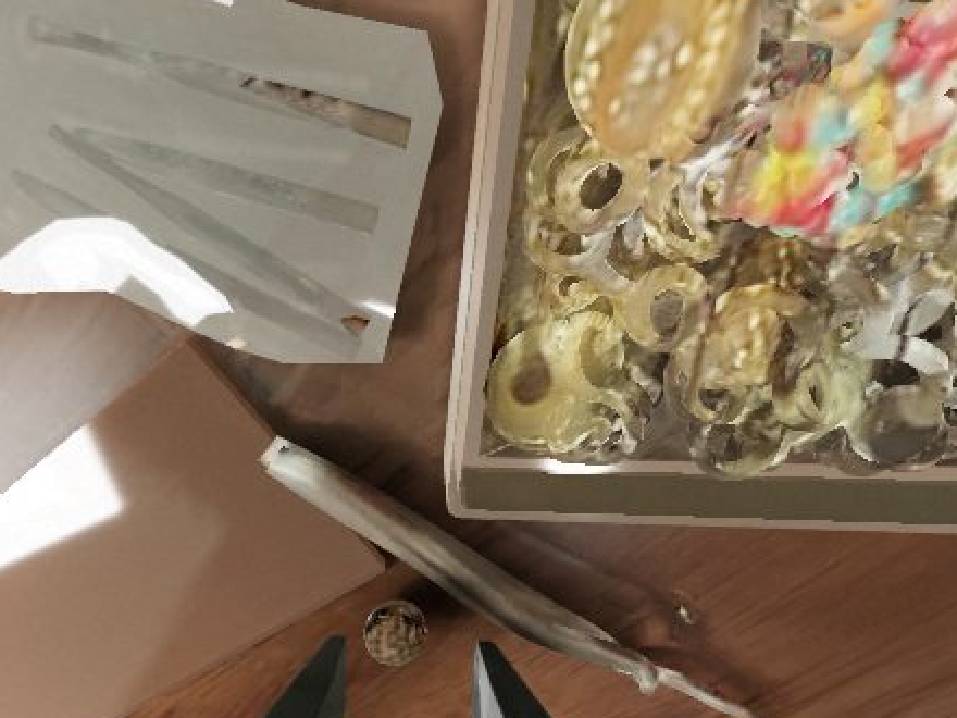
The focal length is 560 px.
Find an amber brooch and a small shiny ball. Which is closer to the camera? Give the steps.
Amber brooch: pixel (675, 9), depth: about 5.8 cm
Small shiny ball: pixel (405, 640), depth: about 10.3 cm
Depths: 5.8 < 10.3
Closer: amber brooch
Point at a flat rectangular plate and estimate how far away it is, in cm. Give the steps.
Pixel: (96, 616)
Endpoints: (12, 487), (180, 685)
Span in pixels = sqrt((180 - 12)^2 + (685 - 487)^2) = 260 px
Real span: about 5.3 cm
Depth = focal length * real span / span in pixels = 560 * 5.3 / 260 = 11.4 cm
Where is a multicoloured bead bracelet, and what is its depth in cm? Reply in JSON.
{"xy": [921, 112], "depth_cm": 5.0}
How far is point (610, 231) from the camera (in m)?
0.074
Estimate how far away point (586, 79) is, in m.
0.062
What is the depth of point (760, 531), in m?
0.106
